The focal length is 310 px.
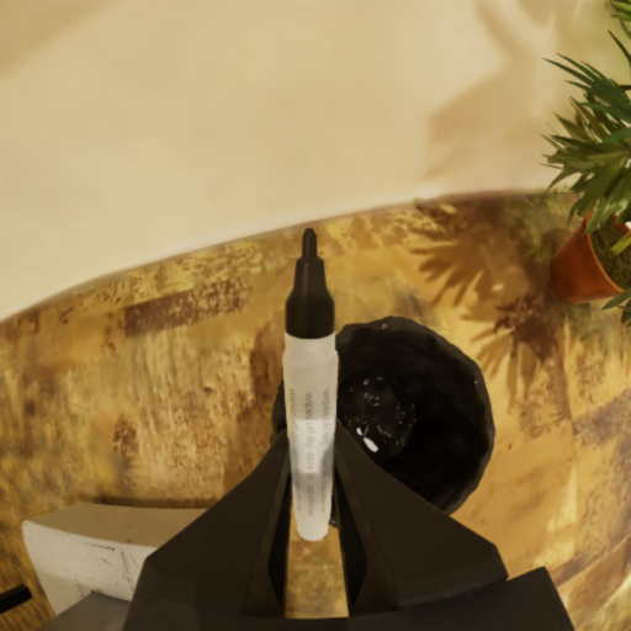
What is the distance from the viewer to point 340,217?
679 mm

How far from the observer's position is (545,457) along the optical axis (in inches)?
20.48

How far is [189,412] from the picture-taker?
0.599 meters

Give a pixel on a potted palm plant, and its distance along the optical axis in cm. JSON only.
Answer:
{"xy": [602, 248], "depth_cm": 44.3}

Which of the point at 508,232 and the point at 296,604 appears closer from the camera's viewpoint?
the point at 296,604

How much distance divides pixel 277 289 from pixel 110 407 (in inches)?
19.56

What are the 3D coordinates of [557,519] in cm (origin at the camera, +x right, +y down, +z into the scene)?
(58.9, 49.6, 47.5)

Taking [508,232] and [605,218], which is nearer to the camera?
[605,218]

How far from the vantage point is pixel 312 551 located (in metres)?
0.515

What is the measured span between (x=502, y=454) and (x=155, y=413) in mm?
757

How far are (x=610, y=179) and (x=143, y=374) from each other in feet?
2.929

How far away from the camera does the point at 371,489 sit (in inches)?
2.34

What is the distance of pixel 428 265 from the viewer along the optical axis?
64.0 centimetres

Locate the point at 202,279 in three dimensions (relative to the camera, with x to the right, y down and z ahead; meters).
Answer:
(-0.254, -0.082, 0.666)

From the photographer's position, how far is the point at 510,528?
48.8 centimetres

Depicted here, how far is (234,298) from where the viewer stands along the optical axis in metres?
0.650

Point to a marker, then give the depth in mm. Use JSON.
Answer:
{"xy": [307, 377], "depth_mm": 81}

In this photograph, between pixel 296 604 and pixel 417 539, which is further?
pixel 296 604

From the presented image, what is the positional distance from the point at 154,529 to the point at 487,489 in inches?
25.63
